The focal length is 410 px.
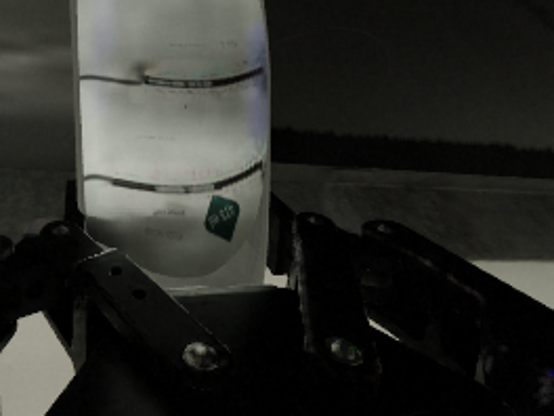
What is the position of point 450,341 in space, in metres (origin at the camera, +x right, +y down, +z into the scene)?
(0.036, 0.029, 0.137)

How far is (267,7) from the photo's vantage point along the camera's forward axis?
0.304 metres

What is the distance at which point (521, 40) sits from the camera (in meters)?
0.440

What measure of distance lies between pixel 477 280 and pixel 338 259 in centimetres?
3.4

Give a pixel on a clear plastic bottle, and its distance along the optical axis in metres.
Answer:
[189,7], 0.120 metres

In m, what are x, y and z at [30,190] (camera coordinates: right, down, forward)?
(-0.268, -0.013, 0.394)

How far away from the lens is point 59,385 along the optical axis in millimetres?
367

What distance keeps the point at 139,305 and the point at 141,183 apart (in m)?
0.049

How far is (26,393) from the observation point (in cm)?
34.9

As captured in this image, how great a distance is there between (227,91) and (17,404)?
361 millimetres

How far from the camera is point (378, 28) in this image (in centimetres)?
36.6

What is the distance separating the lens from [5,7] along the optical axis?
0.223 metres

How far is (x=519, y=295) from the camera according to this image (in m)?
0.127

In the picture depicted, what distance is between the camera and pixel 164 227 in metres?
0.130

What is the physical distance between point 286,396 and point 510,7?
0.408 m
